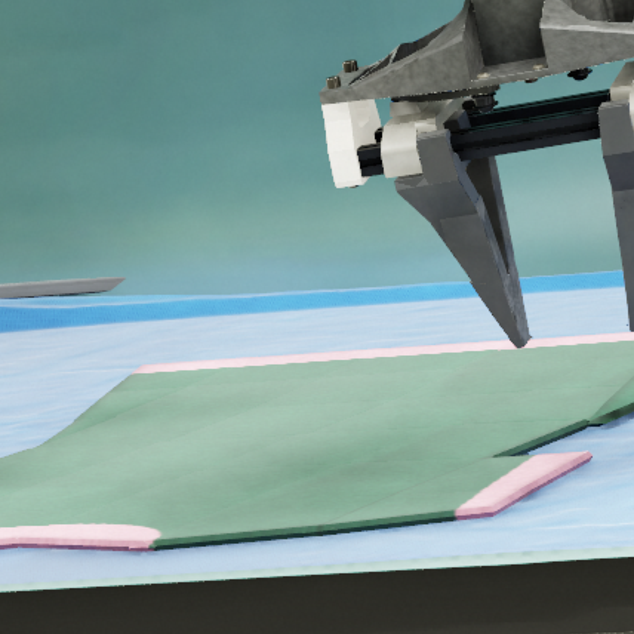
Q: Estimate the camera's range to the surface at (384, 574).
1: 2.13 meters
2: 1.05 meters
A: 1
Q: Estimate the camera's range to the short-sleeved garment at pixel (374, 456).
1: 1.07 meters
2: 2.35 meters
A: 2
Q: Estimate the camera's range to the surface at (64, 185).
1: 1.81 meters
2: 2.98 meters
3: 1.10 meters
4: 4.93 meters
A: 2
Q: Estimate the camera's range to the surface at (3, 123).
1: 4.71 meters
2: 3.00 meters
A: 2
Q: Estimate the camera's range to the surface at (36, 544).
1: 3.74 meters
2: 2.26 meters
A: 2
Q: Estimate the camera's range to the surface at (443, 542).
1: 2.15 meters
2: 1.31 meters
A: 1
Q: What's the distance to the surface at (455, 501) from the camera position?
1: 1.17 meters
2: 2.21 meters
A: 2
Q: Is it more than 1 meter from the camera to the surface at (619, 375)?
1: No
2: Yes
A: 2
